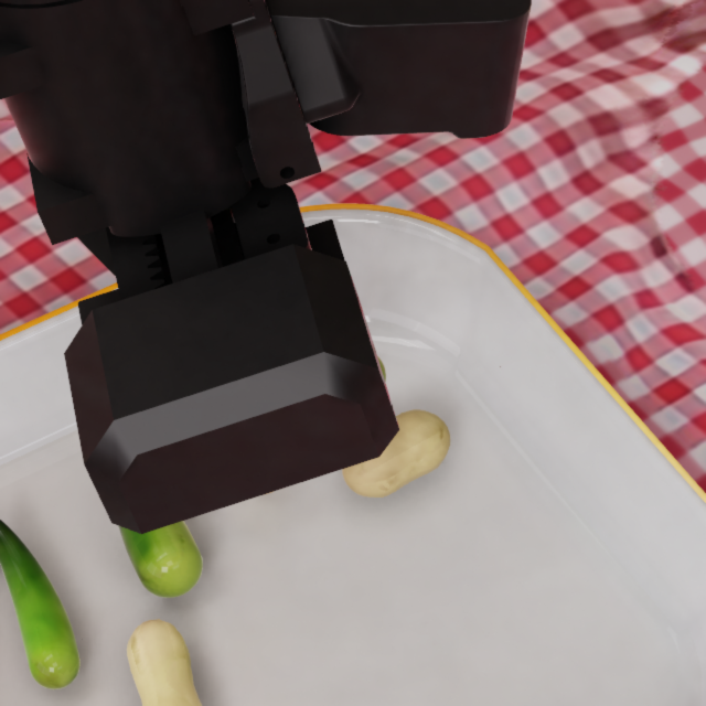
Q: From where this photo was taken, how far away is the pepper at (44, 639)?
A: About 0.67 metres.
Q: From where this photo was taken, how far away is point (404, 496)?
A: About 0.71 metres.
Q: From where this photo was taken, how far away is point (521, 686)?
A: About 0.67 metres.
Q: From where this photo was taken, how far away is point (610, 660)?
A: About 0.68 metres.
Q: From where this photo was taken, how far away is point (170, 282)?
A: About 0.59 metres.
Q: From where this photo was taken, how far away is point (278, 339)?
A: About 0.55 metres.
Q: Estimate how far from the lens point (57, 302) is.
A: Point (57, 302) sits about 0.77 metres away.
